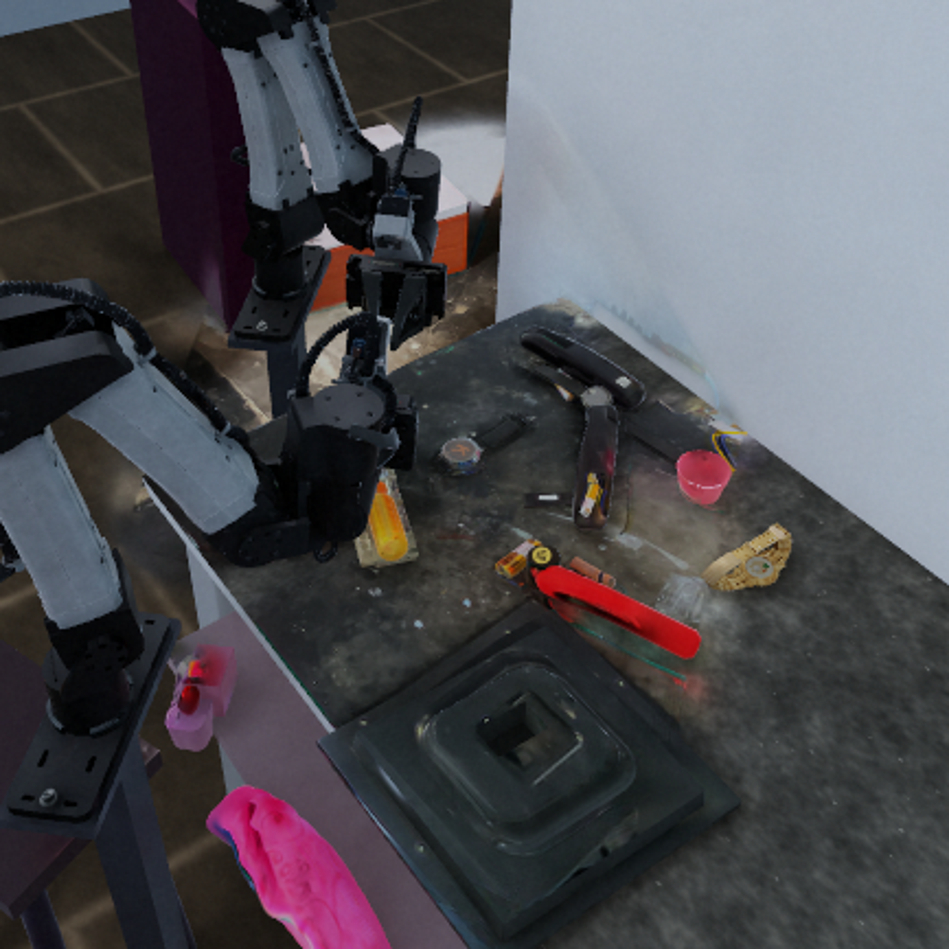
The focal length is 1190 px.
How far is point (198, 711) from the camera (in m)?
1.213
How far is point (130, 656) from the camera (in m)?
0.953
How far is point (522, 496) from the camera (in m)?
1.267
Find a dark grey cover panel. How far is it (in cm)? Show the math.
Position in the image: (544, 757)
Edge pixels: (402, 861), (639, 696)
Size in pixels = √((639 - 402)² + (861 - 696)²) = 289 px
Physical size ≈ 25.2 cm
Depth = focal length · physical size / size in pixels = 1190 · 25.2 / 289 = 103.8 cm
